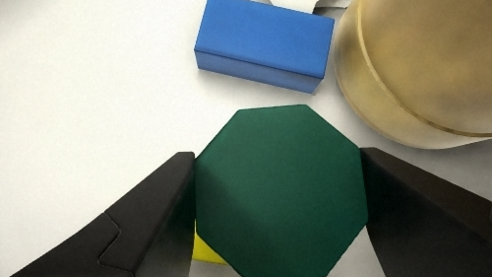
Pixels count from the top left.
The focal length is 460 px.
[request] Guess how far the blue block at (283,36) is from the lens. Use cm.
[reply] 21.1 centimeters
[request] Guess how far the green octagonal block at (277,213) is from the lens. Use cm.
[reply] 10.1 centimeters
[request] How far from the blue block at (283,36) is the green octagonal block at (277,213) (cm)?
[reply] 12.1 centimeters
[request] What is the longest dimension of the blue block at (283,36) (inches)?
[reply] 2.3 inches
